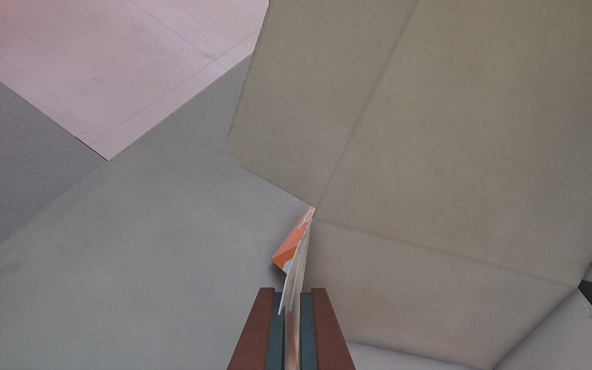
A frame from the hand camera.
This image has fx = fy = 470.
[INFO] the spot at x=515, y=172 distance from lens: 6 inches
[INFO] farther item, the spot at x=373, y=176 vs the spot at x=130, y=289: The spot at x=130, y=289
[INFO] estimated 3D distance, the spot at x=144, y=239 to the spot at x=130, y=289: 1 inch
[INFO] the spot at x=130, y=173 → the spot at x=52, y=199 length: 21 inches
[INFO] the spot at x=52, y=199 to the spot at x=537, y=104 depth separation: 23 inches
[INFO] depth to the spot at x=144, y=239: 10 inches
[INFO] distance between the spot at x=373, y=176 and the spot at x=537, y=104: 2 inches
